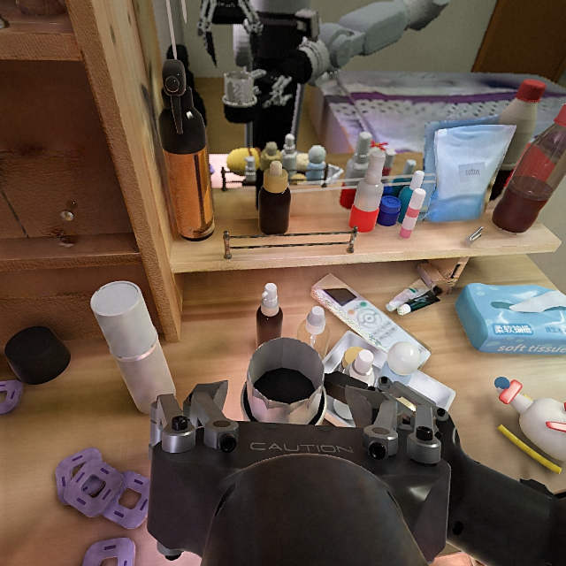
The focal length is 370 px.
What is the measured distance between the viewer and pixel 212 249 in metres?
0.483

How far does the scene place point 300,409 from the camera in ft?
0.777

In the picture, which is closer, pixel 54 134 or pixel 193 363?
pixel 54 134

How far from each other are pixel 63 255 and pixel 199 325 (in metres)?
0.199

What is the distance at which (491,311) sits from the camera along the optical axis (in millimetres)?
496

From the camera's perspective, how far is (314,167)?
49.1 cm

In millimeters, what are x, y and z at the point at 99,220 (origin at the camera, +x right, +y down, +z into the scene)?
(-195, -66, 389)

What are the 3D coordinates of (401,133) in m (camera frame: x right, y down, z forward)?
(0.154, -0.194, 0.473)

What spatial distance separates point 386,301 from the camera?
0.570 metres

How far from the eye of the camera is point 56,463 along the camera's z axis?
1.255ft

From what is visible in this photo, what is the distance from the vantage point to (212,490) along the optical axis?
0.313 ft

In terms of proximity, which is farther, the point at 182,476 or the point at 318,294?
the point at 318,294

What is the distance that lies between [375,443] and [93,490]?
1.194 ft

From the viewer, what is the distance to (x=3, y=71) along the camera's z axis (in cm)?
28.4

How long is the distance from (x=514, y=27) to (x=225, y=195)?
38.4cm

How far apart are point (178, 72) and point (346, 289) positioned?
353 millimetres
